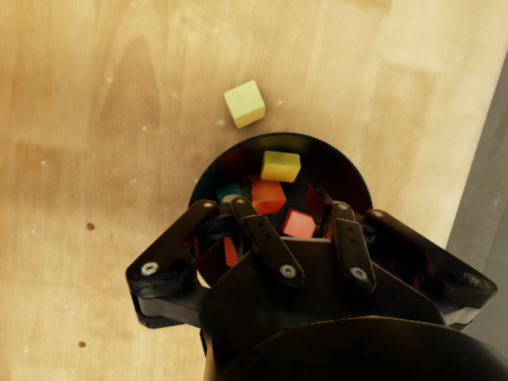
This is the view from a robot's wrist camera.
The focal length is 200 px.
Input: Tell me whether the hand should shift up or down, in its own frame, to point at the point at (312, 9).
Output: up
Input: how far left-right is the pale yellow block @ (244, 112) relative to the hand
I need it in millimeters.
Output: left 28 millimeters
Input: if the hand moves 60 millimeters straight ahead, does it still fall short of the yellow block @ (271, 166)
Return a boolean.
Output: false
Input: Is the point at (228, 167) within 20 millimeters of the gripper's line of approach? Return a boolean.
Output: false
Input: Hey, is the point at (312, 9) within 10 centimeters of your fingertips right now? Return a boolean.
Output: false
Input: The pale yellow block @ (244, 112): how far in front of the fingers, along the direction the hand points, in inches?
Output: approximately 2.6 inches
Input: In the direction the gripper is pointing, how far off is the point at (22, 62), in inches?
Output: approximately 4.2 inches
